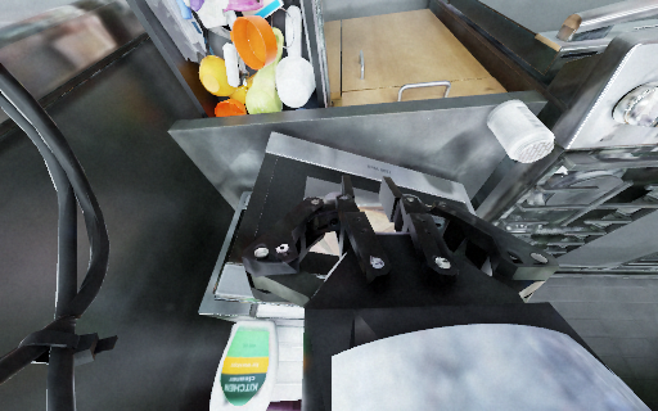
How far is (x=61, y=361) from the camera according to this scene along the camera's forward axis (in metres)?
0.061

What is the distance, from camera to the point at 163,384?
0.391 m

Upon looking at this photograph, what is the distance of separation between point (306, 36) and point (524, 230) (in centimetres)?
74.6

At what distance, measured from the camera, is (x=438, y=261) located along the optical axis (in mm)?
77

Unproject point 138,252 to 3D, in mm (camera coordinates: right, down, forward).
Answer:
(-330, 81, 350)

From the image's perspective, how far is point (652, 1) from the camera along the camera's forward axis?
29.2cm

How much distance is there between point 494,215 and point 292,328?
55.5 cm

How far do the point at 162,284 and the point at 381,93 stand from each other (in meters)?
0.612

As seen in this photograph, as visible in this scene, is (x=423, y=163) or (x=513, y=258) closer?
(x=513, y=258)

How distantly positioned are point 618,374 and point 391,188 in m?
1.009

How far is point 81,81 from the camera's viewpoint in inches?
11.18

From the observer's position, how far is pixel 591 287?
69.8cm

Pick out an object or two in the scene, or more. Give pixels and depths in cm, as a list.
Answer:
- cabinet door [395,49]: 60.4 cm
- white spray bottle [234,387]: 33.6 cm
- stove grate [581,159]: 31.9 cm

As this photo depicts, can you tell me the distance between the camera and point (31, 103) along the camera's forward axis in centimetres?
7.7

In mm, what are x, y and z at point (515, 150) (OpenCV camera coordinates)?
(284, -83, 307)

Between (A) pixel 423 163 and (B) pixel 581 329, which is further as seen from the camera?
(B) pixel 581 329

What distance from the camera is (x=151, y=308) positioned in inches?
14.55

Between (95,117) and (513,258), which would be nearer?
(513,258)
